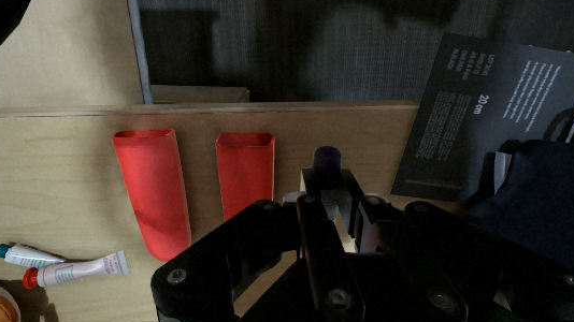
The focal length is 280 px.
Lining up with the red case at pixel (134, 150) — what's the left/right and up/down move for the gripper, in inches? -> 5.2 to the left, 0.3 up
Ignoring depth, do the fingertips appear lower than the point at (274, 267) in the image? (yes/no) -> no
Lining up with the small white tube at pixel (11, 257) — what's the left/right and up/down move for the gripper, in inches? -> 10.2 to the left, 3.6 down
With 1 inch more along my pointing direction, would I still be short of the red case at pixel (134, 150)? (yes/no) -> yes
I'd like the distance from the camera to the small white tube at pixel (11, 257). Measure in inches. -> 9.5
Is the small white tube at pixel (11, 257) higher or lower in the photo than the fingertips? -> lower
